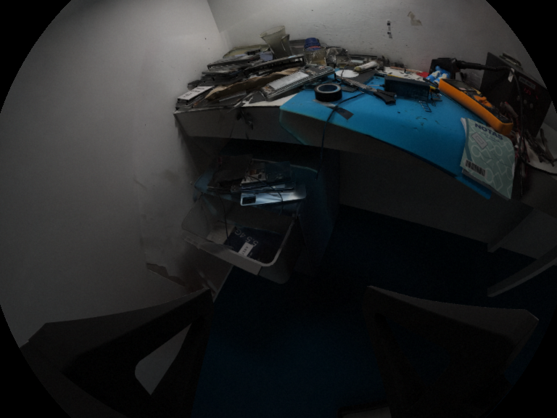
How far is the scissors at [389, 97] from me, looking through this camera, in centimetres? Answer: That's 29.2 centimeters.
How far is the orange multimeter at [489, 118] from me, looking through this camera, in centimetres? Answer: That's 19.6 centimeters.
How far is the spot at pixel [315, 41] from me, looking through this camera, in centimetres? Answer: That's 43.0 centimeters.
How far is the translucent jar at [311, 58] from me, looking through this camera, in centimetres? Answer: That's 44.3 centimeters.
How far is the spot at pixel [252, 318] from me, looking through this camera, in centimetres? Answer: That's 84.7 centimeters.
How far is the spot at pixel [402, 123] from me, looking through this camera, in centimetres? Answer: That's 26.0 centimeters.
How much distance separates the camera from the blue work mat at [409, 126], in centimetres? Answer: 25.5 centimeters.
